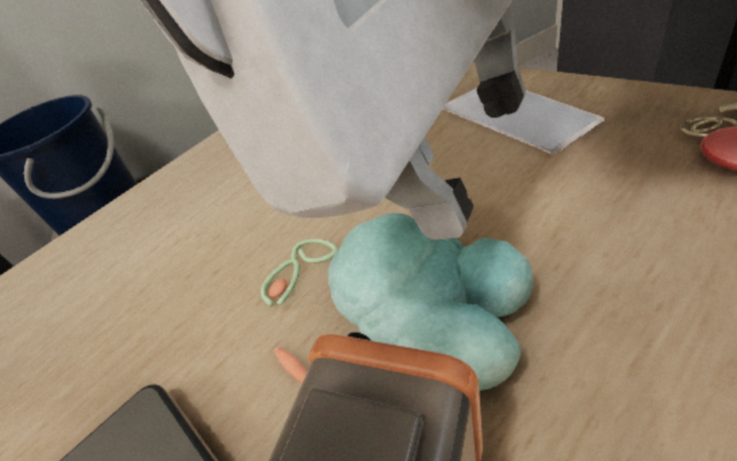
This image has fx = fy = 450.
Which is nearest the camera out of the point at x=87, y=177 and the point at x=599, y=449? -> The point at x=599, y=449.
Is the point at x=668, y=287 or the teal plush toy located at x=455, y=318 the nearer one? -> The teal plush toy located at x=455, y=318.
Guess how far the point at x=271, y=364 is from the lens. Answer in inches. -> Around 9.3 inches.
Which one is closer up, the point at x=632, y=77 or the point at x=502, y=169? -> The point at x=502, y=169.
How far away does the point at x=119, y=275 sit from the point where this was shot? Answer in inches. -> Around 12.4 inches.
